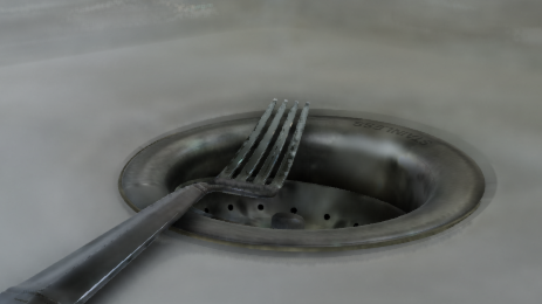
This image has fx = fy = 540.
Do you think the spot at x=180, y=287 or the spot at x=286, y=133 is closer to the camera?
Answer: The spot at x=180, y=287
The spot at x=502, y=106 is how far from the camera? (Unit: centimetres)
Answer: Around 21.7 centimeters
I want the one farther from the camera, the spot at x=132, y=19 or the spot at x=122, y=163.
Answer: The spot at x=132, y=19
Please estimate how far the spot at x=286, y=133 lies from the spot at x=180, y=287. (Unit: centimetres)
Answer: Around 11.7 centimeters
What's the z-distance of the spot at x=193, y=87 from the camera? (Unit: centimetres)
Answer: Around 25.4 centimeters
